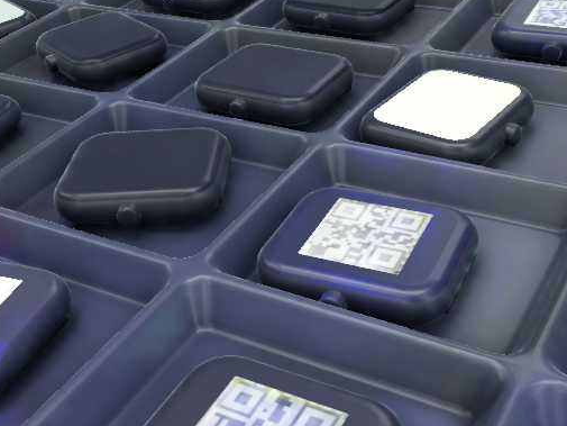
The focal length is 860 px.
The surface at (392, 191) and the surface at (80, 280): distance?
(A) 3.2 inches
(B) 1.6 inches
A
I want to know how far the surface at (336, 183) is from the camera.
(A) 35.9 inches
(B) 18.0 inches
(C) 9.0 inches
C
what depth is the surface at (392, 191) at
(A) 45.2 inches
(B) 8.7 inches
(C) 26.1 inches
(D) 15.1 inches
B
